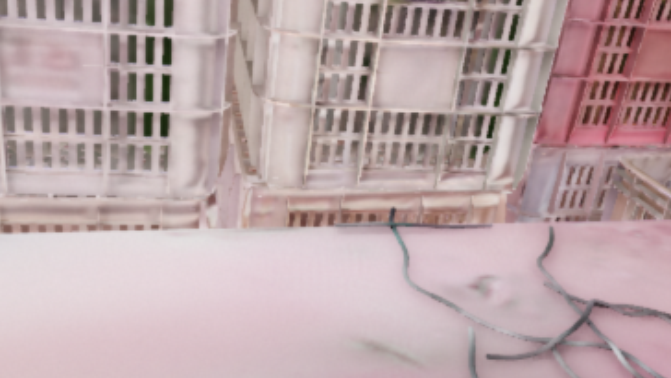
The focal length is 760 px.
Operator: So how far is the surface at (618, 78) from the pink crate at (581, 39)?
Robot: About 83 millimetres, straight-line.
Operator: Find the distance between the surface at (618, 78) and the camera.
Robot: The depth is 1022 millimetres.
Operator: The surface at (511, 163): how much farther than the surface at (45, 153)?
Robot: About 124 millimetres further away.
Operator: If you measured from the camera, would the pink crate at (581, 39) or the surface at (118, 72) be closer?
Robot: The surface at (118, 72) sits closer.
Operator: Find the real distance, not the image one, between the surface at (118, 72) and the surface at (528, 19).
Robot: Roughly 430 millimetres in a straight line.
